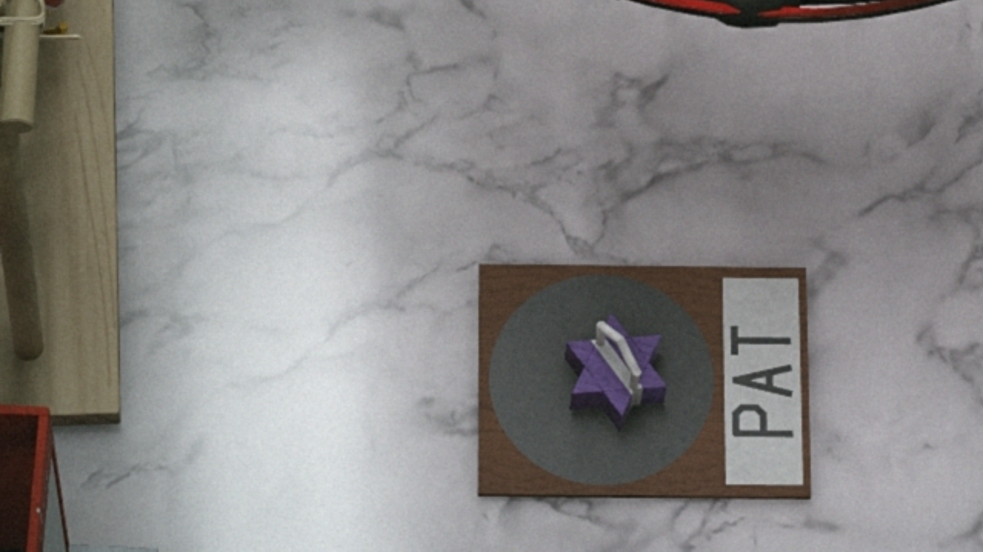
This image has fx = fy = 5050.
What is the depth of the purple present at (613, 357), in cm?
237.1
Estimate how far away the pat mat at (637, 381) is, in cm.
238.7
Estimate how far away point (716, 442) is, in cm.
237.4
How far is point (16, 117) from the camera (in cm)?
202.1
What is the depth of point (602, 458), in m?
2.365
